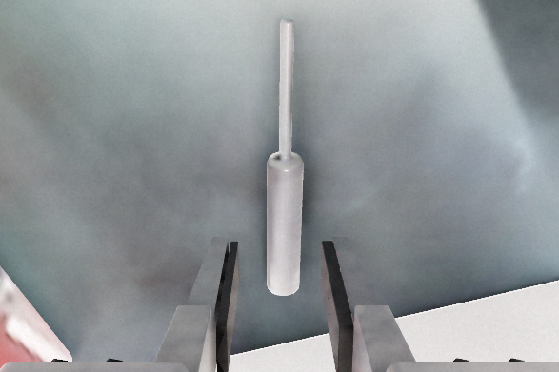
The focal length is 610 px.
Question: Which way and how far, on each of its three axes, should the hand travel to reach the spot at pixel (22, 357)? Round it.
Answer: 8 centimetres left, 4 centimetres down and 2 centimetres forward

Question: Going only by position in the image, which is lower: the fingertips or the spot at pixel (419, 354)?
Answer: the spot at pixel (419, 354)

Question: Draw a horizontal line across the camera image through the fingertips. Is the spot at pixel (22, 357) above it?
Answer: no

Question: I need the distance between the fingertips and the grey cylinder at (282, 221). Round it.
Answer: about 2 centimetres

